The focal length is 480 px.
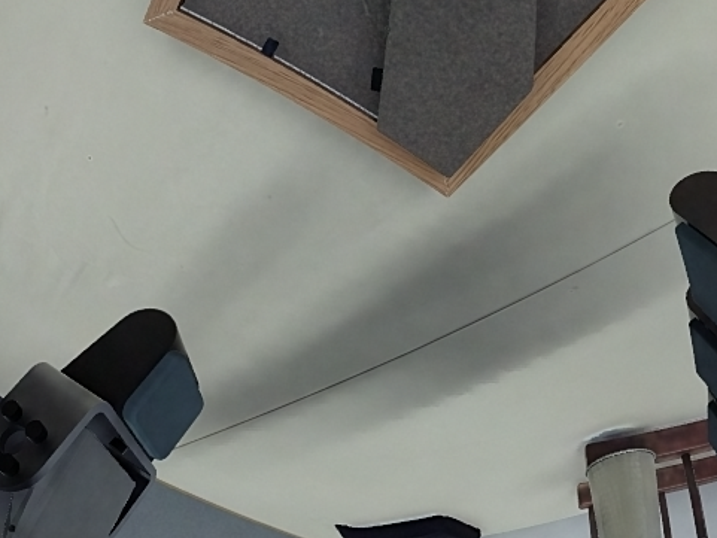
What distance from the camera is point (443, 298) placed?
24.4cm

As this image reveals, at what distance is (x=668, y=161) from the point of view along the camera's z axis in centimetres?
17.3

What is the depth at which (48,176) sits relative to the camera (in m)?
0.20

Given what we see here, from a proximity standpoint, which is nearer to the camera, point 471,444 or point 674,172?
point 674,172

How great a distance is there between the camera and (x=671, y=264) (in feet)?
0.69

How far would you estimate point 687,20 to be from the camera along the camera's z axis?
0.429ft

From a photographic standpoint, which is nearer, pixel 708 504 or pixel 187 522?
pixel 708 504

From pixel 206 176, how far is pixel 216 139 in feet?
0.07

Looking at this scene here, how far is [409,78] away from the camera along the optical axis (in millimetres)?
130

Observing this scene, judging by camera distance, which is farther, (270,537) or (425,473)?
(270,537)

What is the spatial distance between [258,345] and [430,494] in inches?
10.99

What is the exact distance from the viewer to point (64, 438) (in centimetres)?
6.6

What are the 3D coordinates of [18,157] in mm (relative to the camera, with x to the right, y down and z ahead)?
(-173, -60, 196)

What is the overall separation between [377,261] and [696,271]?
16.3 centimetres

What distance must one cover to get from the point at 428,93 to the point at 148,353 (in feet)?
0.34

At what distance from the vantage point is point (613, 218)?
0.648 ft

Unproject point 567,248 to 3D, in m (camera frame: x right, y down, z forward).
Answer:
(0.100, -0.011, 0.213)
